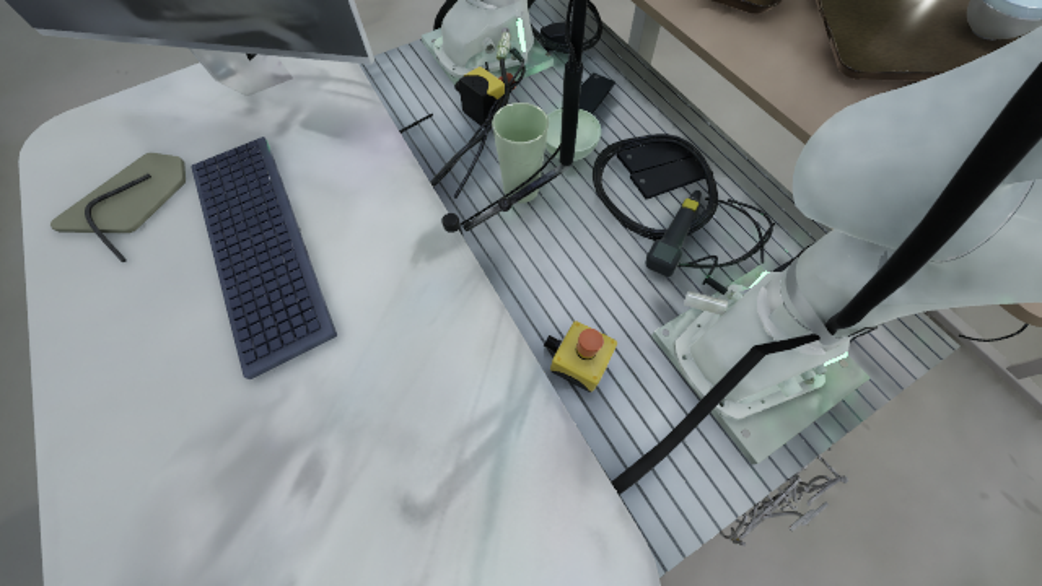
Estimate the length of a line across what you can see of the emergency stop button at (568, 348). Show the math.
Physical size ≈ 10.0 cm
Endpoints: (547, 338), (606, 367)
Size in pixels = √((606 - 547)² + (367 - 338)²) = 66 px
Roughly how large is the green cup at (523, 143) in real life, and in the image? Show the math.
Physical size ≈ 11.7 cm
Endpoints: (516, 102), (529, 177)
Size in pixels = √((529 - 516)² + (177 - 102)²) = 76 px
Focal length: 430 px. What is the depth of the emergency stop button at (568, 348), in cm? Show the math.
Depth = focal length · physical size / size in pixels = 430 · 10.0 / 66 = 65.2 cm
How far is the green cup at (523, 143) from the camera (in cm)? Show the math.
Depth = focal length · physical size / size in pixels = 430 · 11.7 / 76 = 66.2 cm
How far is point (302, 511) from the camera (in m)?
0.534
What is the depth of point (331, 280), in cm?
67.2
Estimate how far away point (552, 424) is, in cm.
56.7
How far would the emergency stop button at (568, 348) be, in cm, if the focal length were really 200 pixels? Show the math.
Depth = focal length · physical size / size in pixels = 200 · 10.0 / 66 = 30.3 cm
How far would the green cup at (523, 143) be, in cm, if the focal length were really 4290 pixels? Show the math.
Depth = focal length · physical size / size in pixels = 4290 · 11.7 / 76 = 660.4 cm
